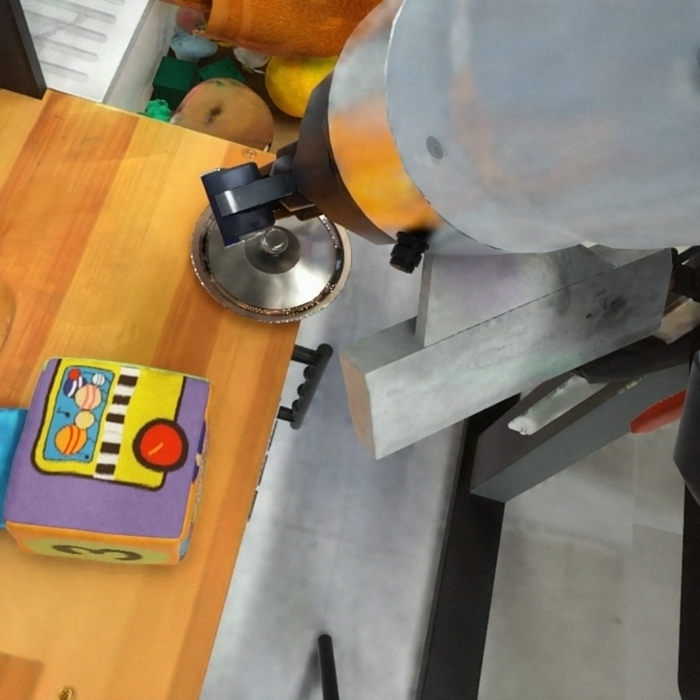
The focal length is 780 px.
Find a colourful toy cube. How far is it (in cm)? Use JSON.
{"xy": [120, 434], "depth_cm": 35.3}
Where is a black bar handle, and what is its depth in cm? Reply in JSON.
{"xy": [295, 414], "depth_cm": 77.9}
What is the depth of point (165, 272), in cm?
47.7
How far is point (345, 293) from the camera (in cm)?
114.8
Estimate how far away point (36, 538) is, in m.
0.352
